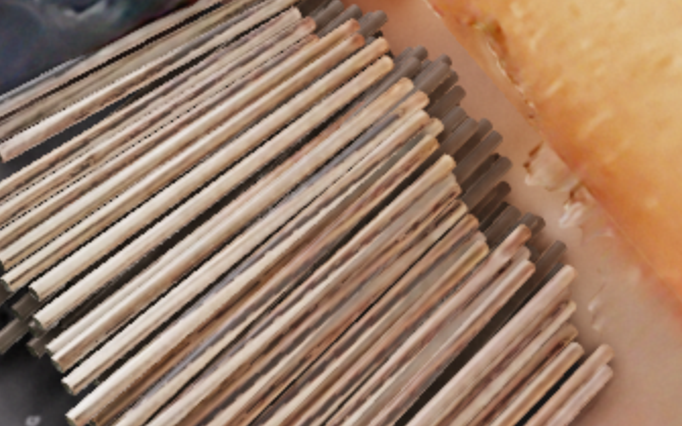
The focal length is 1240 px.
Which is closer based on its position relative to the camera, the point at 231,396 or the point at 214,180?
the point at 231,396

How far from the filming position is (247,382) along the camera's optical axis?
82.1 centimetres

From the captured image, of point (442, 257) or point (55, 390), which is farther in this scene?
point (442, 257)

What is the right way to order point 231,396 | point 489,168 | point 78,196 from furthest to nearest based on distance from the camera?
1. point 489,168
2. point 78,196
3. point 231,396

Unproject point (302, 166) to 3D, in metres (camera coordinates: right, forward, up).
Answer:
(-0.028, 0.893, 0.034)

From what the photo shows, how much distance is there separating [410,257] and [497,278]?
0.080 m

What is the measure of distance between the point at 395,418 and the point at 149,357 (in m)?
0.191

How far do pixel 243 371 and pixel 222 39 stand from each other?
284mm

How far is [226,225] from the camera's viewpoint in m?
0.857

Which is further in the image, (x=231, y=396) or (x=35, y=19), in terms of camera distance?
(x=35, y=19)

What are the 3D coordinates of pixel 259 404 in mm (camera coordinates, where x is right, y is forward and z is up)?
(-55, 831, -129)

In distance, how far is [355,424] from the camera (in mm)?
866

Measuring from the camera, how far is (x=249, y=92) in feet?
3.086

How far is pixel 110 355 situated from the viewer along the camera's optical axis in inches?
30.82

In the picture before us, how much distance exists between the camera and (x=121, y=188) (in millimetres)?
881

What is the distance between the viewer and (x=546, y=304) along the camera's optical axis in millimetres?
944

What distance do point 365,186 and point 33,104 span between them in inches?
9.99

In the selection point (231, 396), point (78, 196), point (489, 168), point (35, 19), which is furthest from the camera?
point (489, 168)

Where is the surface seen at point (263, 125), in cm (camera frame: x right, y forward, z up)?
(-5.8, 92.4, 6.5)

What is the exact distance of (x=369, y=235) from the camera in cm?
87.6

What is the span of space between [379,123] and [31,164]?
0.254 metres

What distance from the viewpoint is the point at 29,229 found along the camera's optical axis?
0.850 meters

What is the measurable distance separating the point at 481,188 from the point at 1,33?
0.387 metres
